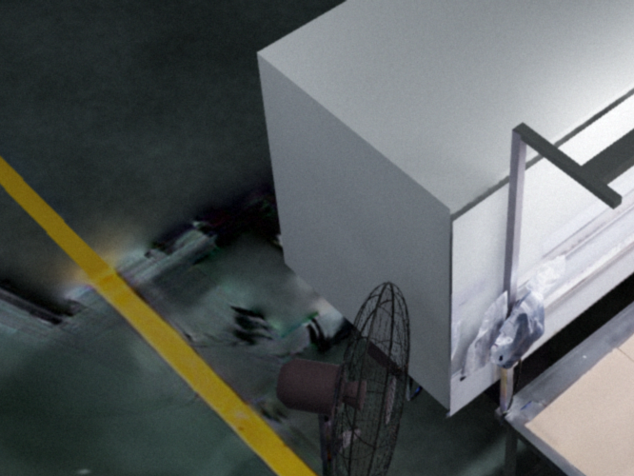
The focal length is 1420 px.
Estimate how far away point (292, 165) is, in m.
4.384
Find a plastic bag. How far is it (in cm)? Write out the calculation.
Pixel: (487, 346)
Endpoints: (460, 381), (564, 268)
Apparent span = sqrt((564 - 460)^2 + (381 - 268)^2) = 154 px
Actual span ≈ 46.4 cm
Distance = focal length * actual span / apparent span = 1420 * 46.4 / 154 = 427.8 cm
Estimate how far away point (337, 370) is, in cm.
412.8
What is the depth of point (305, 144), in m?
4.232
